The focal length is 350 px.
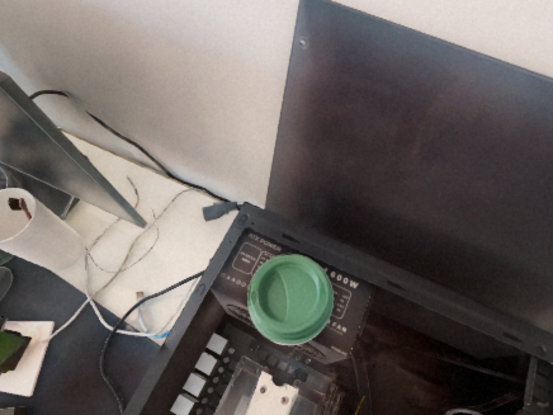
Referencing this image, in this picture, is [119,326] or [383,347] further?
[119,326]

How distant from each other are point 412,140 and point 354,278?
0.143m

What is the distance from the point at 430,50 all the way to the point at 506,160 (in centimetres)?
10.2

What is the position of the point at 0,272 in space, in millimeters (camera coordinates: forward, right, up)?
(534, -401, -93)

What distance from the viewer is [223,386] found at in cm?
43.0

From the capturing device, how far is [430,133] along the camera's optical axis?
0.263 meters

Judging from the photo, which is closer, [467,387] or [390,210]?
[390,210]

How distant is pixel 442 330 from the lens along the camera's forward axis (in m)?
0.426

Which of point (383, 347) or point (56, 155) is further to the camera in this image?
point (383, 347)

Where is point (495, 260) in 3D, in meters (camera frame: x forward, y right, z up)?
(0.332, 0.211, -0.051)

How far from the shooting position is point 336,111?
286 mm

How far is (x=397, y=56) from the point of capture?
0.231 m

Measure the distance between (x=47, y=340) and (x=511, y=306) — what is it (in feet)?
1.938

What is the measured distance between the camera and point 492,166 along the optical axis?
0.260 metres

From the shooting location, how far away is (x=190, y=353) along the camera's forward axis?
396 mm

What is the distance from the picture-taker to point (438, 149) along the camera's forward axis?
0.270 m

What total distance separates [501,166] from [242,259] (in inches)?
9.31
